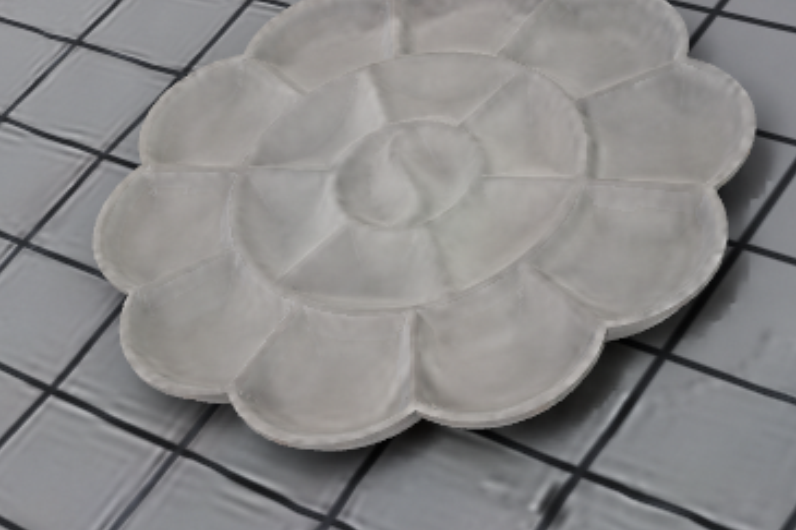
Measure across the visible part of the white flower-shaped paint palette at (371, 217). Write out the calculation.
Physical size ≈ 17.5 cm
Edge pixels: (104, 276), (754, 133)
Apparent size = √((754 - 104)² + (276 - 133)²) = 666 px
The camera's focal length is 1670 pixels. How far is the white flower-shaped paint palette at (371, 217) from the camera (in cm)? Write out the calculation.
Distance from the camera = focal length × physical size / apparent size = 1670 × 17.5 / 666 = 43.9 cm
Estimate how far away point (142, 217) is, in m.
0.475
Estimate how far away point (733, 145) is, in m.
0.421
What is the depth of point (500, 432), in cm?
39.9
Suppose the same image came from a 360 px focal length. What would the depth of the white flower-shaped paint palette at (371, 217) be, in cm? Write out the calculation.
Distance from the camera = focal length × physical size / apparent size = 360 × 17.5 / 666 = 9.5 cm
